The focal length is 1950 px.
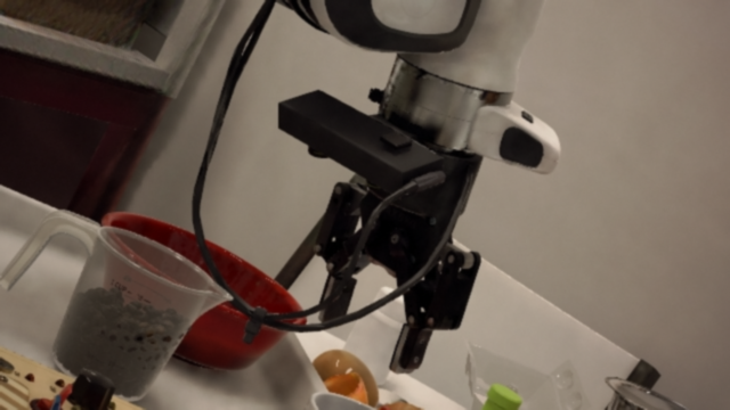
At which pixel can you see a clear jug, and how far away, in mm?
(143,303), 1196 mm

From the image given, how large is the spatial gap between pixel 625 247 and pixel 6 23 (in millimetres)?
749

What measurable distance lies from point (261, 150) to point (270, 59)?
0.12 meters

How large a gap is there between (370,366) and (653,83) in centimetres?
75.0

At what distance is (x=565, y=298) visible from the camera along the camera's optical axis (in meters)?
2.22

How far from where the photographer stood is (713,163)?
214.1 centimetres

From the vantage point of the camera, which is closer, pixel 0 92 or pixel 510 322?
pixel 510 322

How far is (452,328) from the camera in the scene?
138.2 centimetres

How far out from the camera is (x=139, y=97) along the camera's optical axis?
8.093 ft

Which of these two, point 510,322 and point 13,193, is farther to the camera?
point 510,322

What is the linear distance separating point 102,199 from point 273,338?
1.19 m

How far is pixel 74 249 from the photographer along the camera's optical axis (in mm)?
1472

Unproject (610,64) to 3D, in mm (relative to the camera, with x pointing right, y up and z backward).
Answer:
(280, 160, -2225)

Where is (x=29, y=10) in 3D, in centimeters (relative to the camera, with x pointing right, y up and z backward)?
(-39.6, 23.0, -230.7)

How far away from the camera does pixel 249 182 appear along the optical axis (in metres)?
2.48

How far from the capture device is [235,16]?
253.0 cm

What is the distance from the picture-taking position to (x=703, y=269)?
2.13 metres
